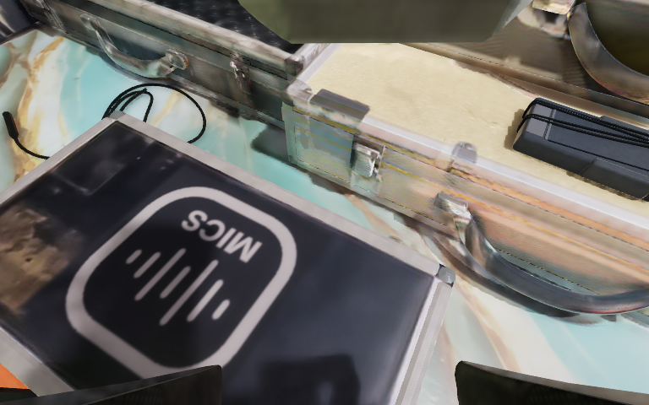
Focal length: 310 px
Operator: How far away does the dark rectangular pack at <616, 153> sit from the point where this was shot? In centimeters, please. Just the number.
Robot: 20.3
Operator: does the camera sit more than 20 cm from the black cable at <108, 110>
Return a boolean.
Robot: true
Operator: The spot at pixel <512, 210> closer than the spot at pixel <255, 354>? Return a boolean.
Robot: false
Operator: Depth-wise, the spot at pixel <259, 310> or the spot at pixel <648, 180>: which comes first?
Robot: spot at pixel <259, 310>
